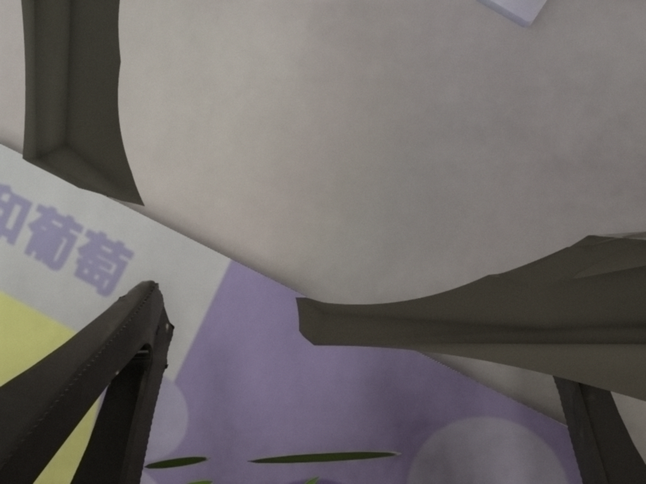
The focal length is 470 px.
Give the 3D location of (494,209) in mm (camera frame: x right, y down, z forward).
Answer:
(54, -10, 147)

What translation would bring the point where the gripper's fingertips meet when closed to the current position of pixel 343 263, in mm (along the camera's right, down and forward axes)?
(-1, -7, 41)

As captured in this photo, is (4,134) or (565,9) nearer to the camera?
(565,9)

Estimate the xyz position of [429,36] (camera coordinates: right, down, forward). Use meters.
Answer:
(0.034, -0.066, 0.149)

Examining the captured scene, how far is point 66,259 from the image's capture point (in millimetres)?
158

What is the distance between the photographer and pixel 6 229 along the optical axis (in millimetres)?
161

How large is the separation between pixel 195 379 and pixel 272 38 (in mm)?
116

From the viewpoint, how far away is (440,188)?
0.488 ft

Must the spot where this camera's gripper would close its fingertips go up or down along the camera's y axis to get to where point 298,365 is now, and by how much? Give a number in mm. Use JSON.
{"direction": "down", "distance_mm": 26}

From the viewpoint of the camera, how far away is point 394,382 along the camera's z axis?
0.478 feet

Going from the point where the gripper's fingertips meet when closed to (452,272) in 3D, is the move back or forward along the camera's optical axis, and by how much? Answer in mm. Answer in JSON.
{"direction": "forward", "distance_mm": 37}

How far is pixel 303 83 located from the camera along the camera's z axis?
15.4 cm

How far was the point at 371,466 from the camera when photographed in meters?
0.146

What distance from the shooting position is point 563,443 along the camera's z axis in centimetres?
14.0

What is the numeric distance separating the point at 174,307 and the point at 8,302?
60 millimetres

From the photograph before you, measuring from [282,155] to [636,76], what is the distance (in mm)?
112

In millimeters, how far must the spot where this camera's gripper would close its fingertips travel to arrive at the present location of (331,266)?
42

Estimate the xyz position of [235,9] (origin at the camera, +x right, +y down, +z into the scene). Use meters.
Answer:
(-0.029, -0.078, 0.156)

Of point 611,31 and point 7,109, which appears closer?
point 611,31

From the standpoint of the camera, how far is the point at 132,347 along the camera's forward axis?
0.092m

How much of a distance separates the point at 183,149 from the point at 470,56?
9.8 centimetres

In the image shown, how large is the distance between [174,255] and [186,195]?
2.1 cm

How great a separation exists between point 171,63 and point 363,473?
0.149m

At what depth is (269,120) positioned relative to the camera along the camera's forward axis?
0.155 meters
